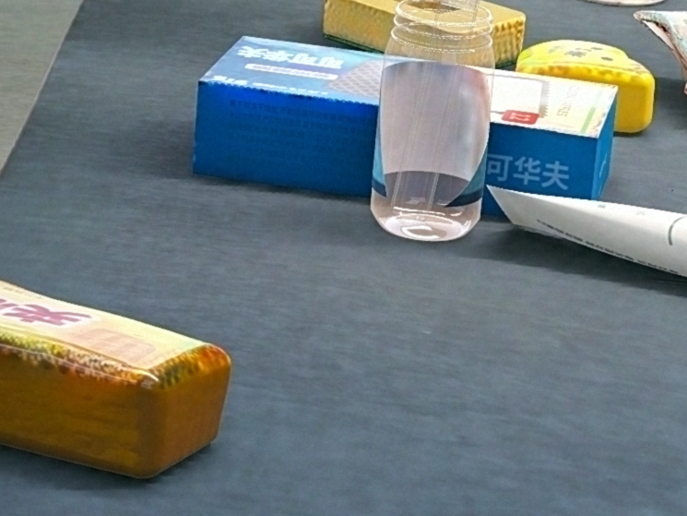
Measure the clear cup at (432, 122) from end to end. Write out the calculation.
True size ~ 11.5 cm
Edge pixels: (422, 240), (442, 22)
Size in the image = sqrt((442 - 422)**2 + (240 - 22)**2) = 219 px
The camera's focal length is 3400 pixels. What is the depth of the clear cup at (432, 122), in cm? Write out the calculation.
Depth = focal length * true size / size in the image = 3400 * 11.5 / 219 = 178.5 cm
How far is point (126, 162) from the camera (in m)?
1.816
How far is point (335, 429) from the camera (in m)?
1.491
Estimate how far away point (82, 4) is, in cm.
210.5
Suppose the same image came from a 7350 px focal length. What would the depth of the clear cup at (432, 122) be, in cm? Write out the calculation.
Depth = focal length * true size / size in the image = 7350 * 11.5 / 219 = 386.0 cm
